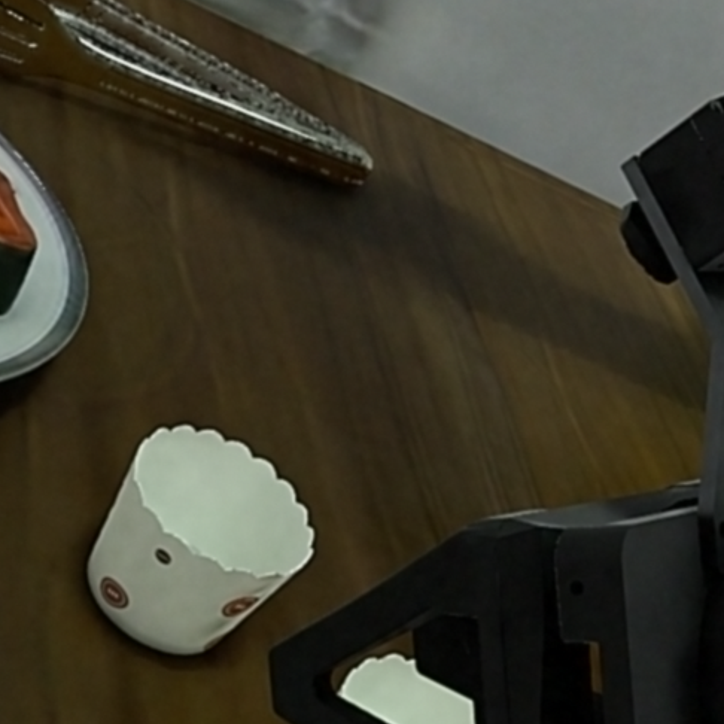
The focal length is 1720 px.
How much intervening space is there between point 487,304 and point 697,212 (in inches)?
20.28

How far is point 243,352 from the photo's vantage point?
67.2 cm

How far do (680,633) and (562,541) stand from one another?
1.07 inches

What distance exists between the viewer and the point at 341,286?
75.7 cm

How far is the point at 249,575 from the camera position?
497 mm

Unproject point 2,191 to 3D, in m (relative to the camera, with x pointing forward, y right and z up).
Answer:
(0.583, -0.120, 0.057)

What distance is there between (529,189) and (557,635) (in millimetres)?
681

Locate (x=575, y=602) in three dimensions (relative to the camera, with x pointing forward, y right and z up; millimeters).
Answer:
(284, 36, -40)

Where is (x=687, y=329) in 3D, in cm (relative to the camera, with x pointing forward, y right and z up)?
(94.4, 18.0, 1.8)

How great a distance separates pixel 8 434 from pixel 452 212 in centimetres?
37.6

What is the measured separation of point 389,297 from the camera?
0.775m

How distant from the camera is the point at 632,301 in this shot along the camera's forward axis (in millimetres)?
930

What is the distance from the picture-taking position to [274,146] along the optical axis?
31.34 inches

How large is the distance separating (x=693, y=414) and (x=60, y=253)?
1.245 feet

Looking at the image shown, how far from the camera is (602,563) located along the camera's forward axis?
0.280 metres

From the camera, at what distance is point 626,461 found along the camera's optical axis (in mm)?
786

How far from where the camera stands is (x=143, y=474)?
0.534 meters
